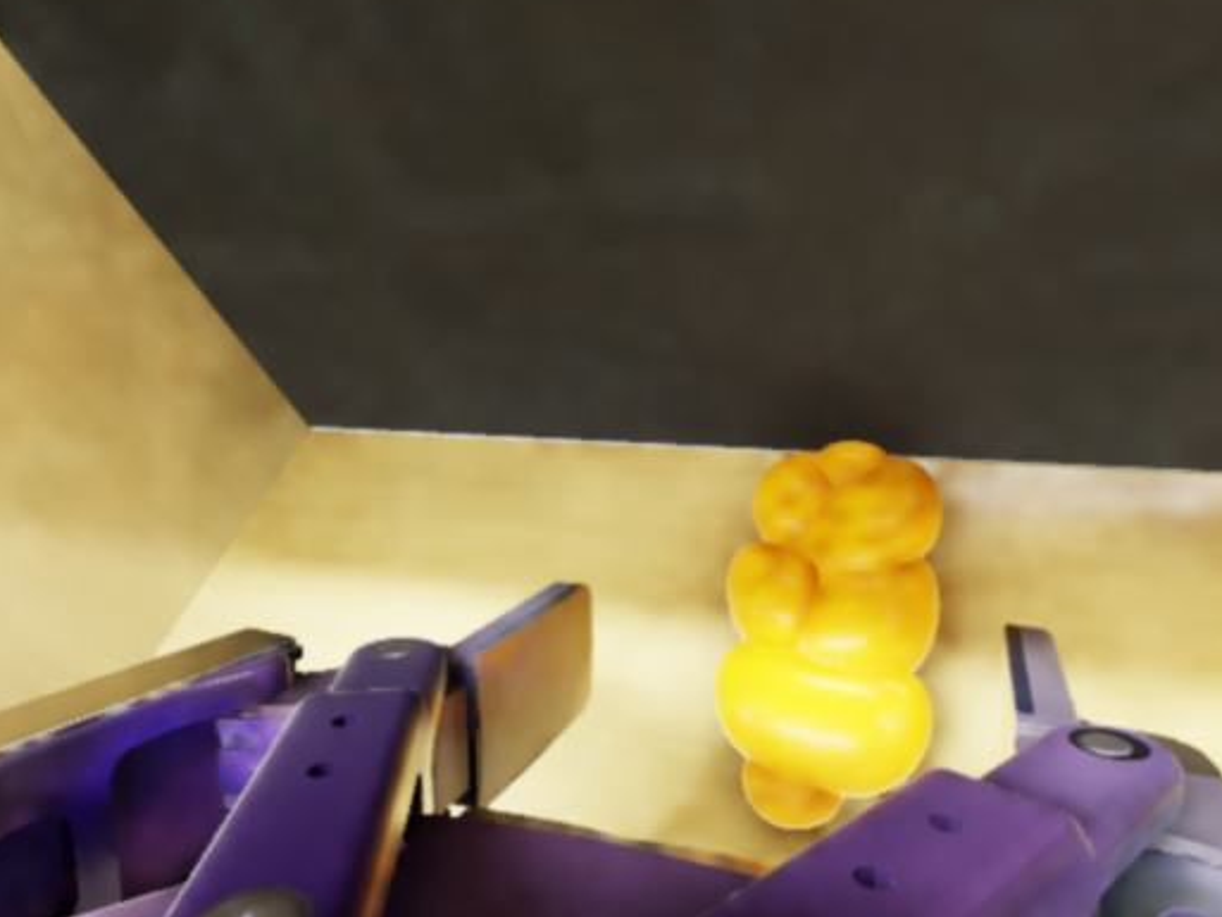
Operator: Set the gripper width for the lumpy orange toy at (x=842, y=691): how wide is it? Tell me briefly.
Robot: roughly 3.5 centimetres
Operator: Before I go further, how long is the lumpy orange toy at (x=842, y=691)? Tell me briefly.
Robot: Around 7.5 centimetres long.
